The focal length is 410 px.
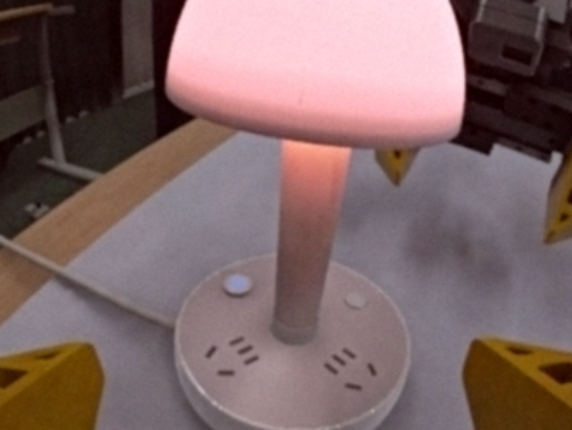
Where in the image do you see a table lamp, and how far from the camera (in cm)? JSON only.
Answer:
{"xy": [304, 355], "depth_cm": 17.6}

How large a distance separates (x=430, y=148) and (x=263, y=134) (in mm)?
445

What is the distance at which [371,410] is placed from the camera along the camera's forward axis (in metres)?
0.153

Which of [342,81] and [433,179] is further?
[433,179]

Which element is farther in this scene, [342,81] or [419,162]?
[419,162]

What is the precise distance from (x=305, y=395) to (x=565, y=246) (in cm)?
31.1

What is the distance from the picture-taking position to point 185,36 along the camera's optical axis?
0.097 m

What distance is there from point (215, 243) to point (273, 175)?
0.388 feet

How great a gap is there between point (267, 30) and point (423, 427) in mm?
183

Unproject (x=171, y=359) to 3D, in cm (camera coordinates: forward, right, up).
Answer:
(20.0, -6.0, -7.4)

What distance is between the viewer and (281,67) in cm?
8.3

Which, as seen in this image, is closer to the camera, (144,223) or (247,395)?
(247,395)

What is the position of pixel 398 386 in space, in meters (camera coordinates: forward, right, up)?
(0.164, 0.049, -0.074)

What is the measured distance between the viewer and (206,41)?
0.090 metres

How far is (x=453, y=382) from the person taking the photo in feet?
0.649

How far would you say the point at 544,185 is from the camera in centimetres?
44.3

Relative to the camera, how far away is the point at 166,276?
255 mm

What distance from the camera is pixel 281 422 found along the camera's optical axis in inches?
5.75
